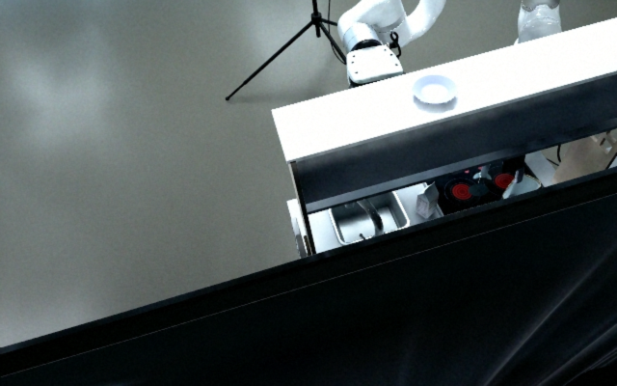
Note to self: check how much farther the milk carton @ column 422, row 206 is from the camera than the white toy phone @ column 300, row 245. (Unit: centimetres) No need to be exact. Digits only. 16
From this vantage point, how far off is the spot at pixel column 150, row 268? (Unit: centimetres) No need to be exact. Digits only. 168
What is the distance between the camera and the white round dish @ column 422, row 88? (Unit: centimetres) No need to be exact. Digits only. 70
